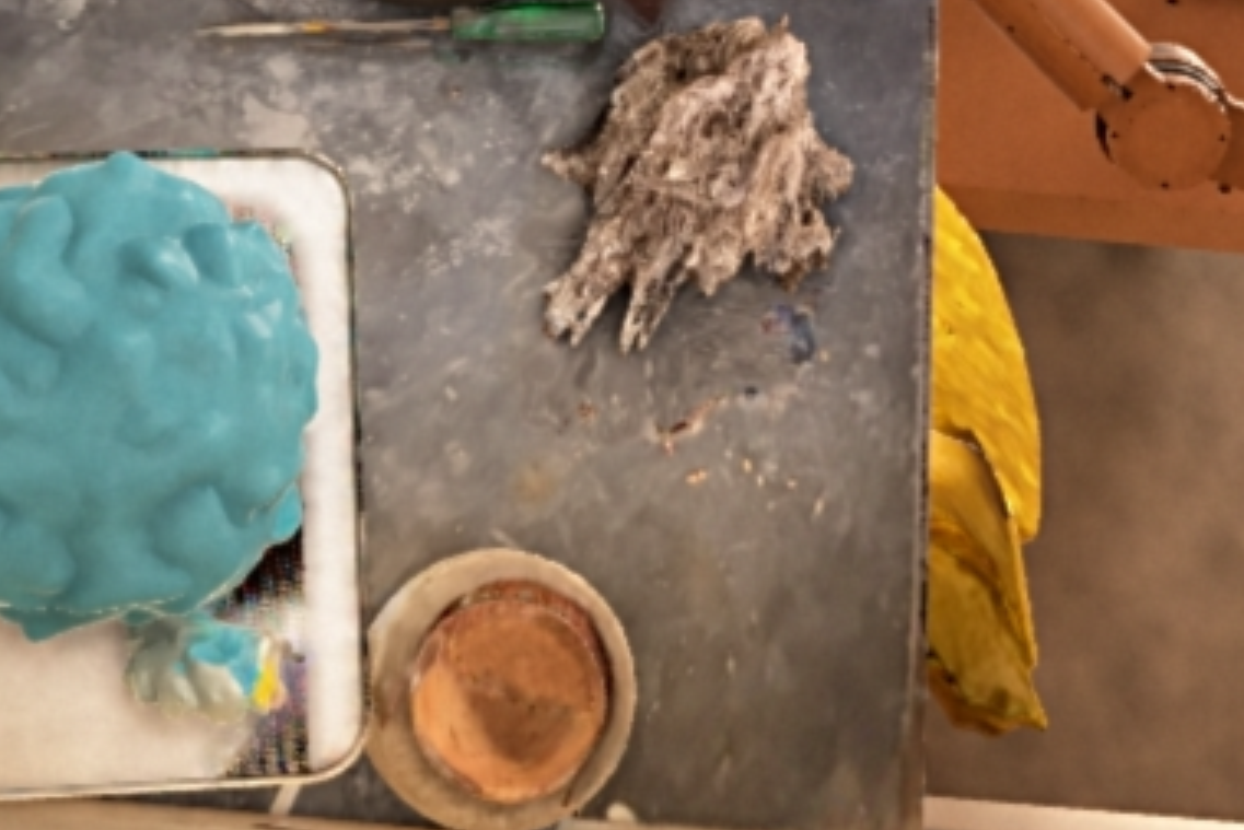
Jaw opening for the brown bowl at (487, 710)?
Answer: 96 millimetres
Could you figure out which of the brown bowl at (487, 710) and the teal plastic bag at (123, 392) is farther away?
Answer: the brown bowl
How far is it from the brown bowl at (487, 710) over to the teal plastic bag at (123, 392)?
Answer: 368 millimetres
